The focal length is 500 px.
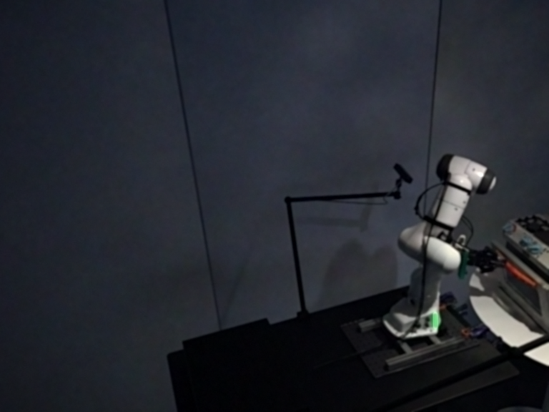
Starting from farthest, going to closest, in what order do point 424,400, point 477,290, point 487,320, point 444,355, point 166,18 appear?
point 477,290 > point 487,320 > point 166,18 > point 444,355 > point 424,400

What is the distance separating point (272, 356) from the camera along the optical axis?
73.09 inches

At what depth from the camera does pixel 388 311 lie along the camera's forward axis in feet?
7.10

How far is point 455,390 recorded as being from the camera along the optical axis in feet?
5.79

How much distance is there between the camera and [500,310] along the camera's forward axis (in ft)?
7.38

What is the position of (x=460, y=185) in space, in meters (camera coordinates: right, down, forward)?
(0.668, -0.073, 1.784)

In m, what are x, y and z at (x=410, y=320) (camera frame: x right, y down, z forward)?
(0.528, 0.442, 1.928)

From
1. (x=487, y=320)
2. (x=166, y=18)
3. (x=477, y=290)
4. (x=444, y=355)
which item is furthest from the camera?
(x=477, y=290)

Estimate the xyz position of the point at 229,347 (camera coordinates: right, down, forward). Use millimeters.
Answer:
(-172, 544, 1918)

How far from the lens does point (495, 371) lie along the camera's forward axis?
1823 mm

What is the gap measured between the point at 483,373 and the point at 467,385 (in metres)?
0.09

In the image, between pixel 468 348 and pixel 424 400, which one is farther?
pixel 468 348

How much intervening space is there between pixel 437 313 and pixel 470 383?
276mm

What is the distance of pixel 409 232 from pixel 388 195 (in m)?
0.49

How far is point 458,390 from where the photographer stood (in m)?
1.76

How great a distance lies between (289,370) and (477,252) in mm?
990

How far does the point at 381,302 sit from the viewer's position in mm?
2222

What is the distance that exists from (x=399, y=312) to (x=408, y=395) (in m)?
0.41

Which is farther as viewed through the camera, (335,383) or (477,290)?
(477,290)

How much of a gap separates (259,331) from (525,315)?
1.19m

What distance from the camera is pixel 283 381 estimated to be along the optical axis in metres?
1.75

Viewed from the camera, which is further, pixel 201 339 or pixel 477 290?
pixel 477 290

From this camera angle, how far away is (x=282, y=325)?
2139 mm
